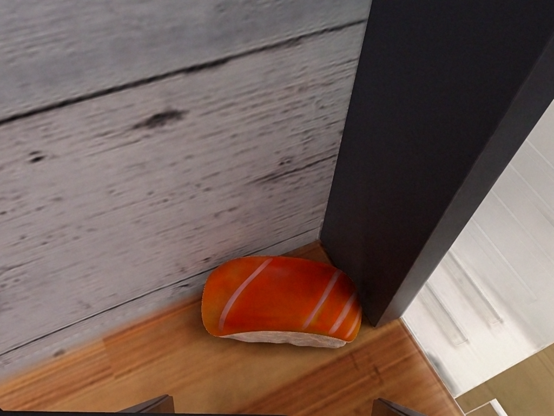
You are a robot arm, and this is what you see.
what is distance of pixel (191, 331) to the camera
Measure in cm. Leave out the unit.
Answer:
20.1
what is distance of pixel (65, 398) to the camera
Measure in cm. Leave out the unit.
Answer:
18.6
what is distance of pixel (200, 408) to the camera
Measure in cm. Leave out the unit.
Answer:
18.6
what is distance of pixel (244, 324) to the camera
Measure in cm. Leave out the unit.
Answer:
18.1
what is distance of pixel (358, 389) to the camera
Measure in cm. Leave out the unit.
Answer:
19.1
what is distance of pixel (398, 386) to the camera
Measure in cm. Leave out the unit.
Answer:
19.2
